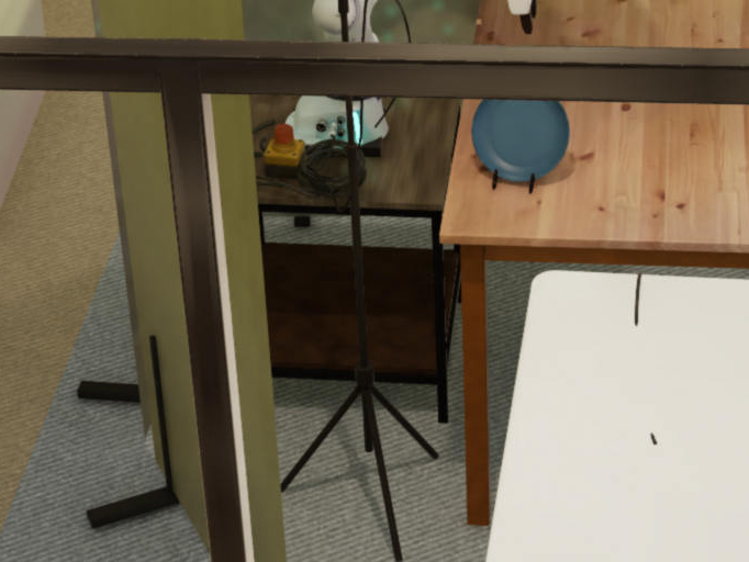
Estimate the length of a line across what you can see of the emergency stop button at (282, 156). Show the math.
Actual size ≈ 11.4 cm
Edges: (277, 177), (291, 126)
Size in the image = √((291 − 277)² + (177 − 126)²) = 53 px
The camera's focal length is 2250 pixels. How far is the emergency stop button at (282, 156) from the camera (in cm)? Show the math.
Depth = focal length × actual size / size in the image = 2250 × 11.4 / 53 = 484.0 cm
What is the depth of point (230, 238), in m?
3.829
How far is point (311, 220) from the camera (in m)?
5.701
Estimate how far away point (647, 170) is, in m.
4.399
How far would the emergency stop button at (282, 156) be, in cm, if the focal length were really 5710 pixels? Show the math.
Depth = focal length × actual size / size in the image = 5710 × 11.4 / 53 = 1228.2 cm
